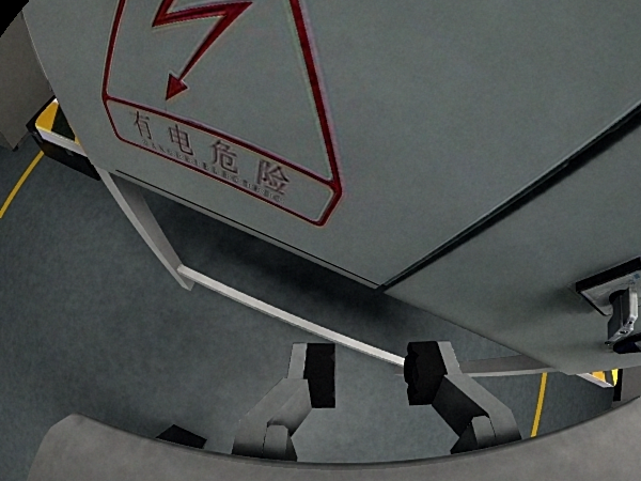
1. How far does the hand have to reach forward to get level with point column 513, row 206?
Looks like 4.3cm.
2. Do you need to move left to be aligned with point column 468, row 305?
No
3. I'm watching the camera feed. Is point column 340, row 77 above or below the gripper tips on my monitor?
In the photo, point column 340, row 77 is above the gripper tips.
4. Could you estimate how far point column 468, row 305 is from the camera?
21.5cm, roughly.
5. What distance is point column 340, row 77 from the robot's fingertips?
Around 10.1cm to point column 340, row 77.
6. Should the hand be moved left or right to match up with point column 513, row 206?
It's right for point column 513, row 206.
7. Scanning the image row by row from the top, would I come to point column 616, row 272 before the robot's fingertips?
Yes.
